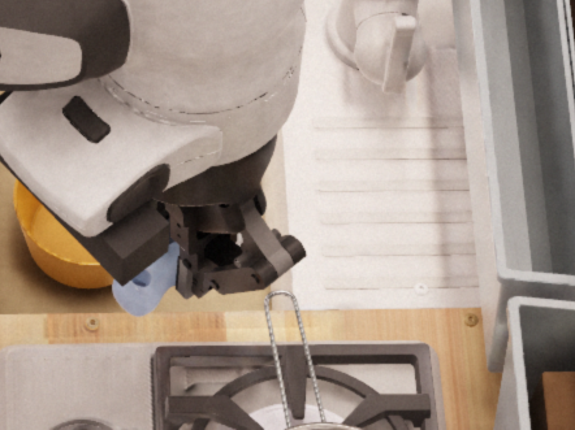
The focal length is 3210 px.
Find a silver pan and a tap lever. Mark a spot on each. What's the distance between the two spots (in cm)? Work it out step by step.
Silver pan: pixel (337, 425), depth ≈ 150.3 cm
Tap lever: pixel (392, 50), depth ≈ 157.6 cm
Offset across the image ≈ 18.1 cm
Depth offset = 157.6 - 150.3 = 7.3 cm
Straight-line distance = √(offset across the image² + depth offset²) = √(18.1² + 7.3²) = 19.5 cm
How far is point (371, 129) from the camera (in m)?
1.647
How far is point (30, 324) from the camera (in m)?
1.577
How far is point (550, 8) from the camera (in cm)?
151.1
